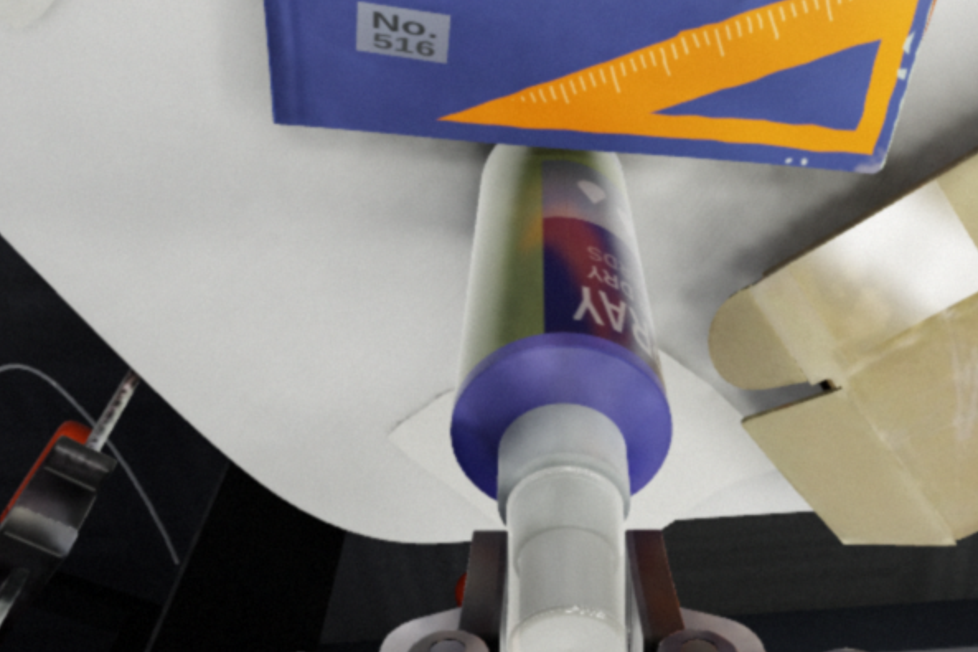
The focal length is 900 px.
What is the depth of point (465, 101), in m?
0.261
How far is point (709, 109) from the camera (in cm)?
26.1
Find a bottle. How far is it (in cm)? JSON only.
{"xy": [530, 405], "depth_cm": 19.5}
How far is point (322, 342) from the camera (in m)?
0.356
